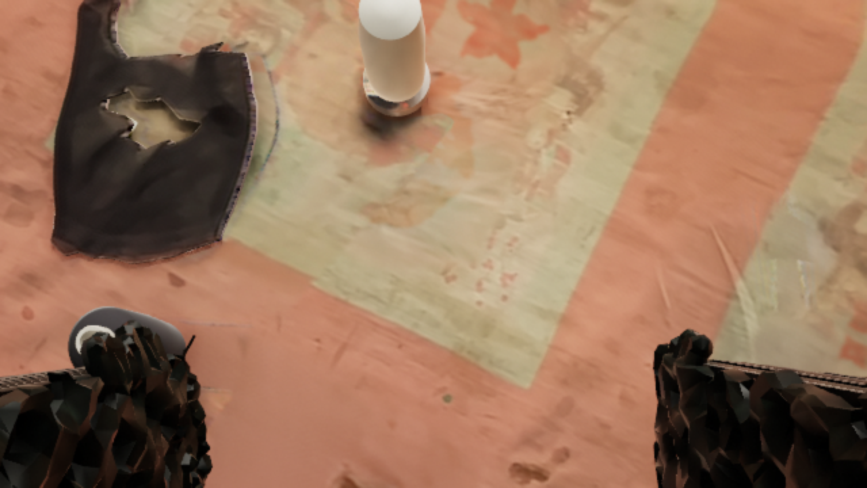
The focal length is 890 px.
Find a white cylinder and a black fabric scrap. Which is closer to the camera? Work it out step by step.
White cylinder: at (397, 65), depth ≈ 33.3 cm
Black fabric scrap: at (182, 201), depth ≈ 38.1 cm
Comparison: 33.3 < 38.1
Closer: white cylinder
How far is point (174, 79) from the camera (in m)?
0.39
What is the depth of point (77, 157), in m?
0.38
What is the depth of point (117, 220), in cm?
38.0
